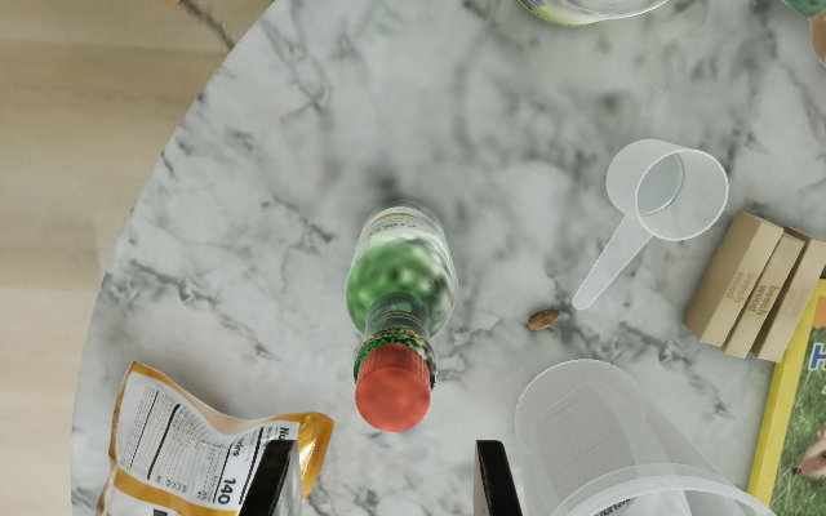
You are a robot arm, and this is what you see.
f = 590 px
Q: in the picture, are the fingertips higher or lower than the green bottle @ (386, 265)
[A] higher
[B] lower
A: B
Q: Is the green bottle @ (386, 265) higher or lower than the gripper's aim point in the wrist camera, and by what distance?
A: 1.9 centimeters up.
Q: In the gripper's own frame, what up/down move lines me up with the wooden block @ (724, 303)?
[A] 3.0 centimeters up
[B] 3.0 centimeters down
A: B
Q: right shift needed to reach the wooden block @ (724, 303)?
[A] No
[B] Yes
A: B
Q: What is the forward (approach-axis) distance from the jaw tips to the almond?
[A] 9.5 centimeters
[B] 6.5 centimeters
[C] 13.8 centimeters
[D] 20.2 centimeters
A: D
